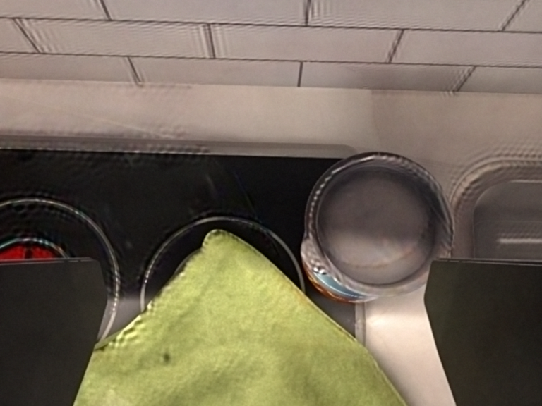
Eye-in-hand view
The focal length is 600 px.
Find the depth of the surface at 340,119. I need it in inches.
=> 14.5 inches
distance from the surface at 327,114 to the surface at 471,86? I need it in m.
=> 0.089 meters
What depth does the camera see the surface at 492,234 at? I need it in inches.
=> 15.6 inches
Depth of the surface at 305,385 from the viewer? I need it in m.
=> 0.312 meters
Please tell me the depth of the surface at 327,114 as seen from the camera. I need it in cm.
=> 37.0 centimeters
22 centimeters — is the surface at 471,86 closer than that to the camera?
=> No
